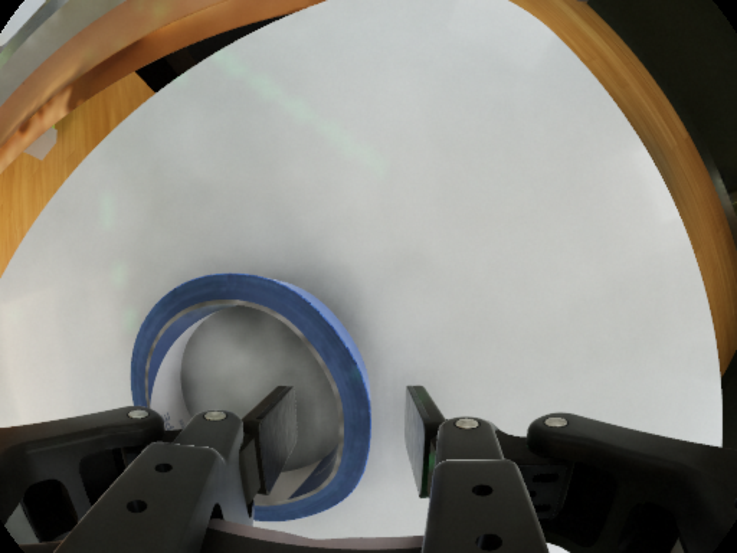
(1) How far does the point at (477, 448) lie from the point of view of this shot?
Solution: 4.4 cm
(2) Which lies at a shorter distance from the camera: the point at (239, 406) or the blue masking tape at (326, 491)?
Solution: the blue masking tape at (326, 491)
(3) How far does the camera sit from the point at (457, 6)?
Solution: 13.1 cm
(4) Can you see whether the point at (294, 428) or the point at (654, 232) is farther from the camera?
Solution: the point at (654, 232)
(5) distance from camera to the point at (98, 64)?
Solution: 11.2 cm
